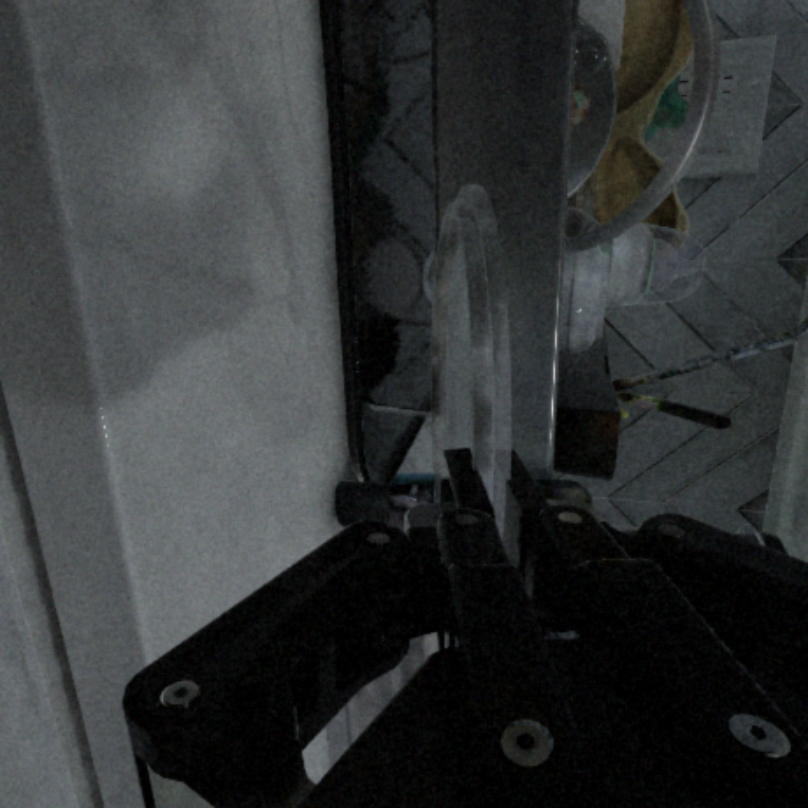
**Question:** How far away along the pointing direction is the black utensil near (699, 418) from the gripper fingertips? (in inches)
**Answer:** roughly 7.8 in

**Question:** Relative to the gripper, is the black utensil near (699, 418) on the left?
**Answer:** no

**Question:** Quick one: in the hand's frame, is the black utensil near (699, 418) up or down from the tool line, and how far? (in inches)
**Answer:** down: 2.1 in

